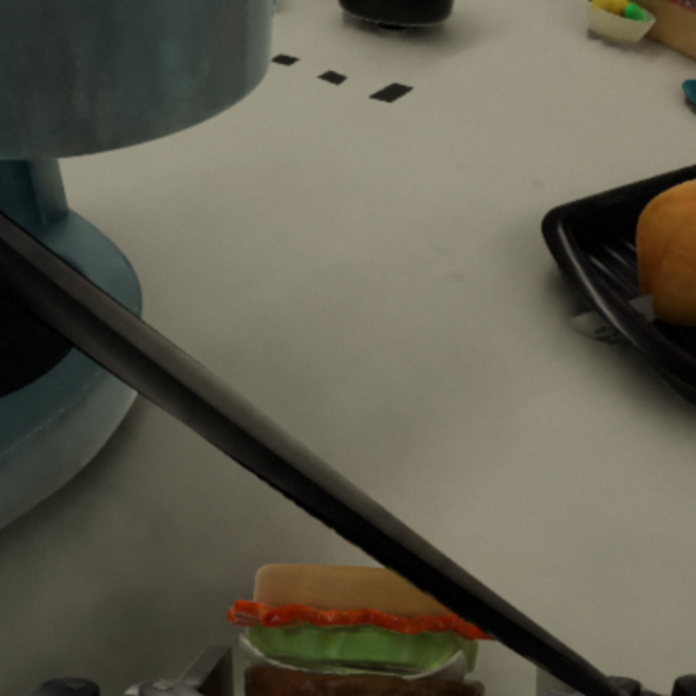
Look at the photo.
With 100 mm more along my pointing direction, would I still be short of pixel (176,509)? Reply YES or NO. NO
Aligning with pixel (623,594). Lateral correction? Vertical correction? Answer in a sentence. Correction is 95 mm to the right and 8 mm up.
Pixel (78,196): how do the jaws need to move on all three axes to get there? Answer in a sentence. That's 175 mm to the left, 212 mm up and 151 mm forward.
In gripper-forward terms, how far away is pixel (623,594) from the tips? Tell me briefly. 53 mm from the fingertips.
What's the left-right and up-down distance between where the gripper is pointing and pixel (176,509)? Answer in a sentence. I'd say 78 mm to the left and 43 mm up.
